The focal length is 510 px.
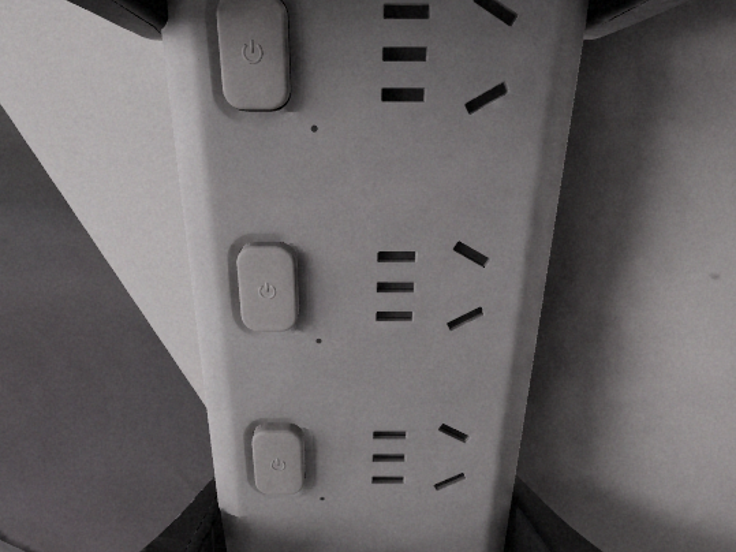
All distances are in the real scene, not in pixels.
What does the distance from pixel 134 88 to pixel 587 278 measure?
17.6 centimetres

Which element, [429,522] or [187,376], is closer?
[429,522]

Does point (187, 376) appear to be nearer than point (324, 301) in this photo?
No

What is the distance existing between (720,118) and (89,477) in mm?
789

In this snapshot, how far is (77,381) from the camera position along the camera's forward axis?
0.714m

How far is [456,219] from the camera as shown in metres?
0.094

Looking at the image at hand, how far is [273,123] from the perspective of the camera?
87 mm

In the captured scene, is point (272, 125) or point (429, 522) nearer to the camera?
point (272, 125)

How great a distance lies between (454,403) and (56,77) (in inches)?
8.98

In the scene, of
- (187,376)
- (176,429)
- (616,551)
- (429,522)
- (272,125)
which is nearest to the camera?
(272,125)

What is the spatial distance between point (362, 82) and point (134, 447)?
77.6 cm

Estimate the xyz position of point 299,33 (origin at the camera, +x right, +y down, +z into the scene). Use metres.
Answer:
(-0.011, -0.040, 0.082)

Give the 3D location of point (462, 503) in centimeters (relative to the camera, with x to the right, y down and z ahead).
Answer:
(2.2, 5.4, 12.0)

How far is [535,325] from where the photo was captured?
107 mm

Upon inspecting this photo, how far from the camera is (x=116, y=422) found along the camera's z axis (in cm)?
72.4

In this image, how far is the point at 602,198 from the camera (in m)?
0.114

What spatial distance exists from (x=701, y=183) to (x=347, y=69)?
0.073m

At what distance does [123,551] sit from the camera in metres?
0.659

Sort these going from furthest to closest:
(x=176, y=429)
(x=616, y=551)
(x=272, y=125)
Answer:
(x=176, y=429), (x=616, y=551), (x=272, y=125)

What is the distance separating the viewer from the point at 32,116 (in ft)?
0.821

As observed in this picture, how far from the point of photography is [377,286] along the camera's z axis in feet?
0.331

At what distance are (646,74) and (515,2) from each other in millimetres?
36

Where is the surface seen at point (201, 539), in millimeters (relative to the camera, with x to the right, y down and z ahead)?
(-37, 58, 110)
